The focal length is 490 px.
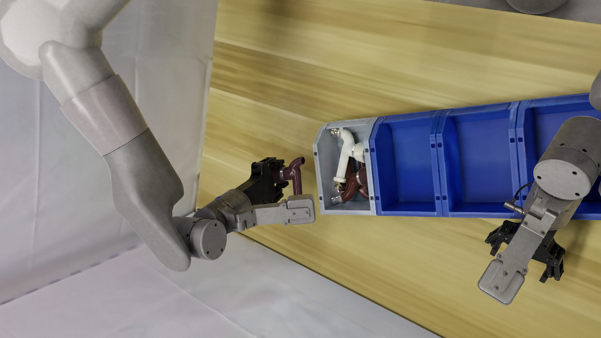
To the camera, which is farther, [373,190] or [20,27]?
[373,190]

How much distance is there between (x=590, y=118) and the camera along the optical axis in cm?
53.6

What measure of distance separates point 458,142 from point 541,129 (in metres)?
0.13

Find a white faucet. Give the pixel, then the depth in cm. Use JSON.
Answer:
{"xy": [350, 147], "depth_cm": 93.4}

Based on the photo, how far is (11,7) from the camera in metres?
0.57

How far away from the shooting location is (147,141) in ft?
2.15

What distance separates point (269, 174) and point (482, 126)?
0.38 m

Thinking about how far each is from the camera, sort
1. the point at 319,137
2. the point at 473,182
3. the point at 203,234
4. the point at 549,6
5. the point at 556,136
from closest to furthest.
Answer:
the point at 556,136
the point at 203,234
the point at 473,182
the point at 319,137
the point at 549,6

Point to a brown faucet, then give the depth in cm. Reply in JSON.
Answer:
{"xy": [352, 183], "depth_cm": 94.1}

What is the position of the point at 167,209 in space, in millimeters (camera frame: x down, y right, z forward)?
(55, -180, 660)

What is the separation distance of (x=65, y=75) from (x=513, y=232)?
0.64 meters

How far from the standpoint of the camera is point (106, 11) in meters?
0.60

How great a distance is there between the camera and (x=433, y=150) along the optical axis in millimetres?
804

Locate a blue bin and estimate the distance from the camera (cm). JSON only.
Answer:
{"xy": [469, 168], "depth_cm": 84.9}

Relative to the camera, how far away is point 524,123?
2.376ft

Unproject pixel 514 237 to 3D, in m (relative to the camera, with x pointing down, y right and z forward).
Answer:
(0.082, 0.258, 0.585)

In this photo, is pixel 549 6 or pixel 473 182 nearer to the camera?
pixel 473 182

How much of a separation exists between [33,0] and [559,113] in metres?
0.75

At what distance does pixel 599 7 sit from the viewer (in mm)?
1091

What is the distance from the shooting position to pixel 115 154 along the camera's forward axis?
0.64 m
